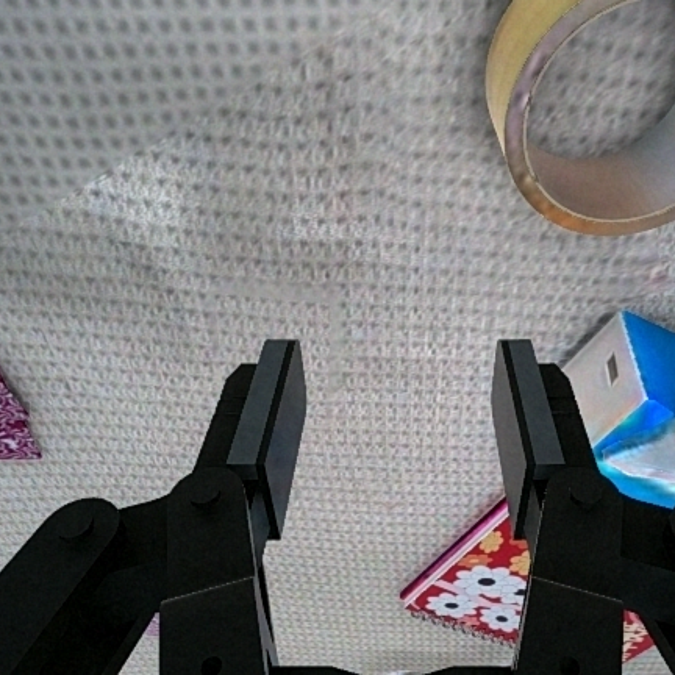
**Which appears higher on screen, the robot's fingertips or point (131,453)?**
The robot's fingertips

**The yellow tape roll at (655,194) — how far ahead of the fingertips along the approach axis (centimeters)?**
11.3

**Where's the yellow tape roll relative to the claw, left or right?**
right

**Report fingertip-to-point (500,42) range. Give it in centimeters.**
14.5

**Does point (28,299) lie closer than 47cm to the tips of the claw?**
Yes

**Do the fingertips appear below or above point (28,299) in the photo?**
Below

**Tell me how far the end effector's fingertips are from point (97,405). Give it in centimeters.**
27.7

